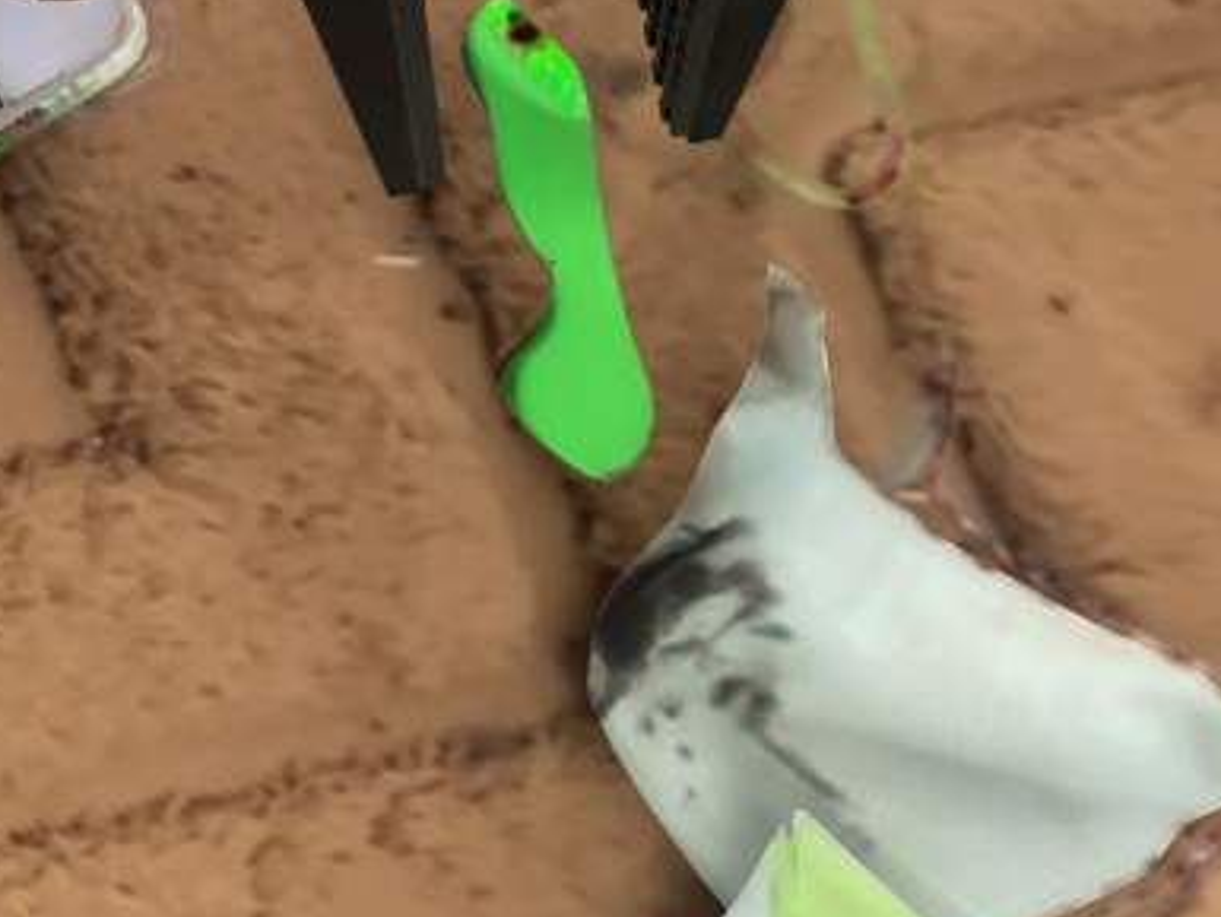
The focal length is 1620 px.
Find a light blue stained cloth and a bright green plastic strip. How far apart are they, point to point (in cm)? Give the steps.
Light blue stained cloth: at (765, 690), depth ≈ 19.0 cm
Bright green plastic strip: at (591, 423), depth ≈ 21.4 cm
Offset across the image ≈ 3.9 cm
Depth offset = 21.4 − 19.0 = 2.4 cm
Total distance = √(offset across the image² + depth offset²) = √(3.9² + 2.4²) = 4.6 cm
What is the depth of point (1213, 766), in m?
0.20
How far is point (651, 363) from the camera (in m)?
0.22
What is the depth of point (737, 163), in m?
0.22
